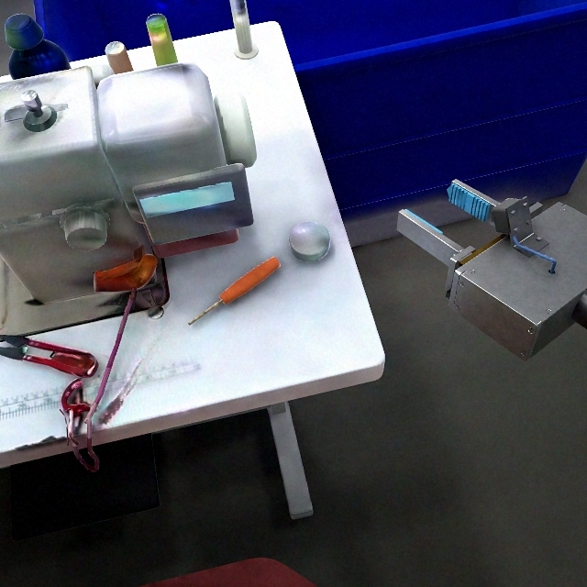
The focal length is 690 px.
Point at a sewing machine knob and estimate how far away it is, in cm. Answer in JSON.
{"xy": [82, 217], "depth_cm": 62.4}
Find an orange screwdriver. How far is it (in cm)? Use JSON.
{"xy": [253, 275], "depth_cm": 73.7}
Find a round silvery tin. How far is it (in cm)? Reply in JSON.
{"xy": [311, 240], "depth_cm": 75.6}
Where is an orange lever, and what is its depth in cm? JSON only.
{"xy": [134, 275], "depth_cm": 69.7}
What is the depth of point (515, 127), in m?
1.38
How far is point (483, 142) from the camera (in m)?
1.40
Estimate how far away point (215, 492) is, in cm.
135.9
